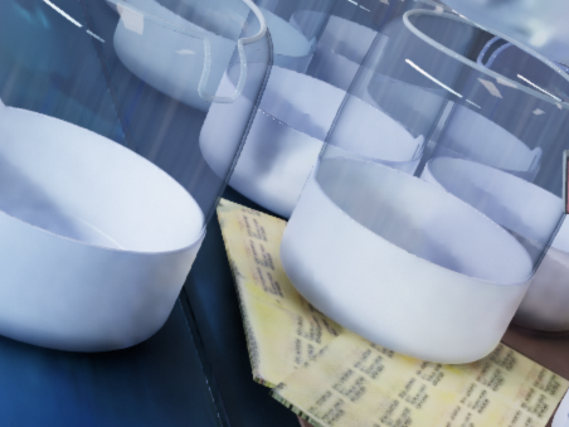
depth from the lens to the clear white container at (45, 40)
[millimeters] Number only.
792
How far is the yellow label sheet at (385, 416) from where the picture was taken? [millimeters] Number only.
923
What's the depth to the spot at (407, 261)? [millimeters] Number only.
996
